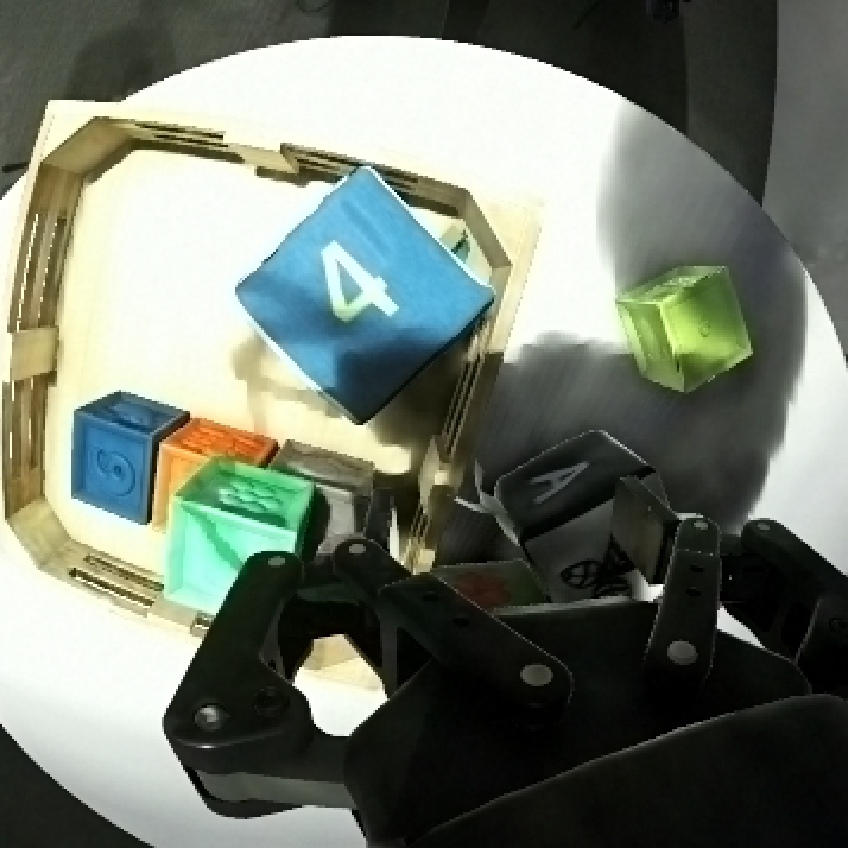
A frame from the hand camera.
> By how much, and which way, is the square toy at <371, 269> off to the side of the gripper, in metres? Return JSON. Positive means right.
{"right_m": -0.048}
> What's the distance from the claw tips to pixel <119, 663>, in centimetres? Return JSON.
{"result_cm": 38.0}
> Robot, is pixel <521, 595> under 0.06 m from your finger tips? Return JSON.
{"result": false}
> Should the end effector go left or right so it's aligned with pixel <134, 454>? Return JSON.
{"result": "left"}
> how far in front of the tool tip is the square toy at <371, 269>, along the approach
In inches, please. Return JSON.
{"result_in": 1.5}
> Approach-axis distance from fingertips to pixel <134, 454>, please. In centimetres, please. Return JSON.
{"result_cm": 6.2}
